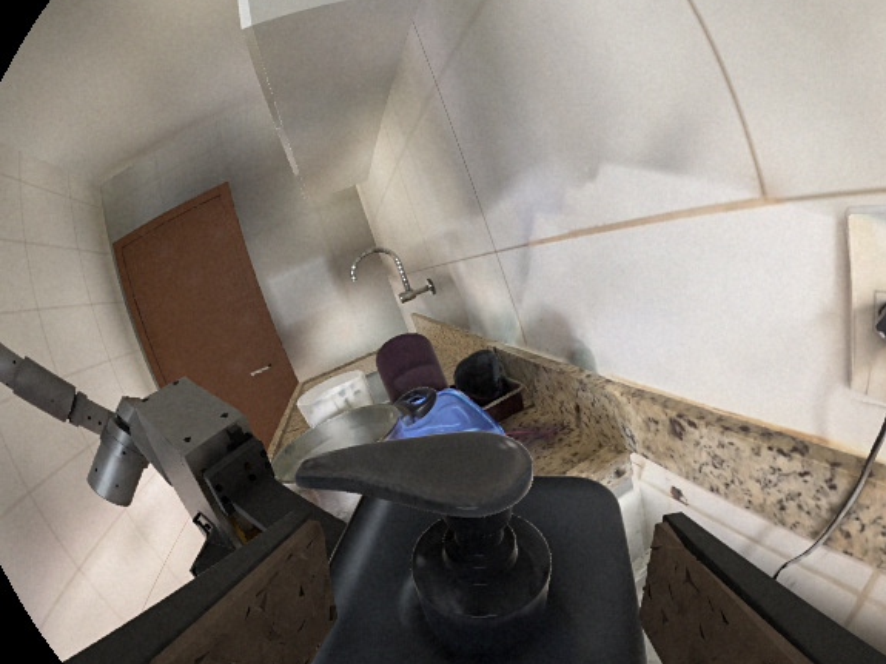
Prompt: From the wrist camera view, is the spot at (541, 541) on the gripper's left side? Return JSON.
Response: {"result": false}

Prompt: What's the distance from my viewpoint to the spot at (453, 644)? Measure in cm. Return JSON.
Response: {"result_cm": 6.2}

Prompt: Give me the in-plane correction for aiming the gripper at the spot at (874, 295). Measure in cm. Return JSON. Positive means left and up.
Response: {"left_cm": -22.1, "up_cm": 7.0}

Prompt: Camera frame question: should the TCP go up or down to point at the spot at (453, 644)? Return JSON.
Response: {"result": "down"}

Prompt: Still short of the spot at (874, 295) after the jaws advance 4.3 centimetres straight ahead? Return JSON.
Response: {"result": true}

